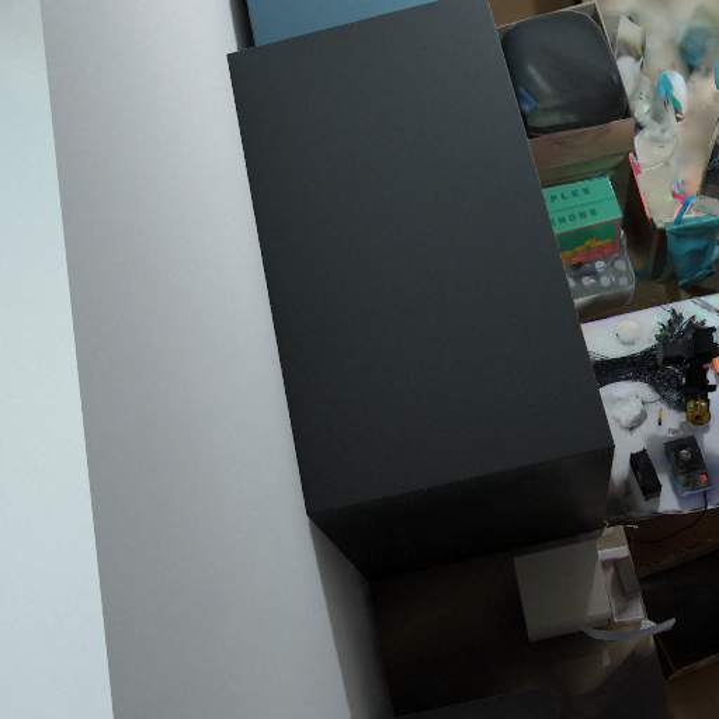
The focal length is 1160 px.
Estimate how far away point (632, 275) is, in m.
3.80
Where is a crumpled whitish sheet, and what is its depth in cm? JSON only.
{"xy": [624, 410], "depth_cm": 330.7}
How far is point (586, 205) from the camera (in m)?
3.63
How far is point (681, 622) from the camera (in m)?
3.42
